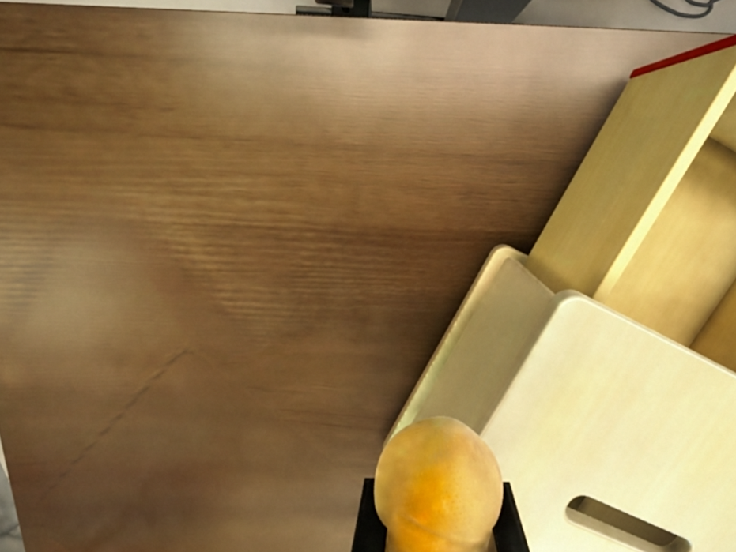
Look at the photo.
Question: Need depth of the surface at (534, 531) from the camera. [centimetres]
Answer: Looks like 18 cm.

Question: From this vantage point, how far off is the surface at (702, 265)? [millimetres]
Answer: Approximately 244 mm.

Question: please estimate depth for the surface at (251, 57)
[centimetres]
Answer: The camera is 25 cm from the surface at (251, 57).

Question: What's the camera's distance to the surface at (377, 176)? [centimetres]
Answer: The surface at (377, 176) sits about 26 cm away.

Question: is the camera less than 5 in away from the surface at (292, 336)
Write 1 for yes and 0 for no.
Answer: 0

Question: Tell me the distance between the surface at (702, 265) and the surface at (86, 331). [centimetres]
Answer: 35 cm or so.

